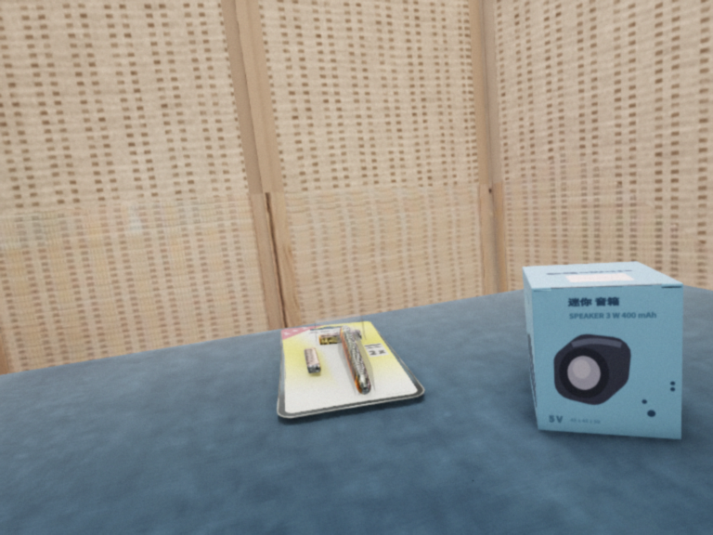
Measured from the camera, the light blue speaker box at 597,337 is 24.3 centimeters away.
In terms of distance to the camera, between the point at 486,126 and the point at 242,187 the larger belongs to the point at 486,126.
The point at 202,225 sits 81.8 centimeters from the camera.
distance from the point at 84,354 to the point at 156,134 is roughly 40.8 centimeters
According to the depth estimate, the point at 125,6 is 74.4 centimeters from the camera.
